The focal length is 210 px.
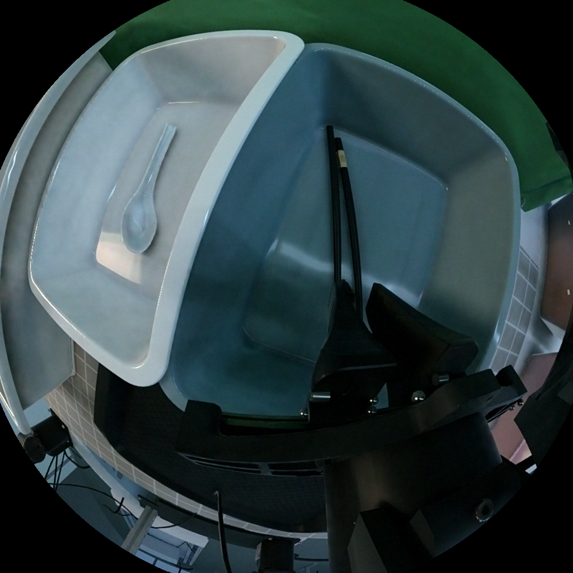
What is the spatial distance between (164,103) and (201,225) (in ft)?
0.859

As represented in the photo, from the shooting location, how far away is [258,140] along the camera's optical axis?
0.357 feet

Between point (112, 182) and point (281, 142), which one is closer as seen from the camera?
point (281, 142)

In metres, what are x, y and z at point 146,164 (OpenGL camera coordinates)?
(-0.165, 0.144, -0.185)

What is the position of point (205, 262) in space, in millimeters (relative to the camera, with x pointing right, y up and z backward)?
(-45, 14, -112)

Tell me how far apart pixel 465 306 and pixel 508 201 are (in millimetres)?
104

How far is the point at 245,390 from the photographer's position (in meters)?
0.135

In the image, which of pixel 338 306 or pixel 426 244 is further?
pixel 426 244

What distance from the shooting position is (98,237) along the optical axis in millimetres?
190

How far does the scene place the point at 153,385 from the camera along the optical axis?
0.652 feet

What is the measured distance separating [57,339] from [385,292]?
385mm

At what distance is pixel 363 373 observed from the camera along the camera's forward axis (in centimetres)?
5.1

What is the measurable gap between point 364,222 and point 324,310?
0.090 metres

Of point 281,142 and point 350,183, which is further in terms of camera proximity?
point 350,183

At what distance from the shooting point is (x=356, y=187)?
0.600 feet

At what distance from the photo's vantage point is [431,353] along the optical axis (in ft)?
0.206

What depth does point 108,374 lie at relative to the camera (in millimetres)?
168
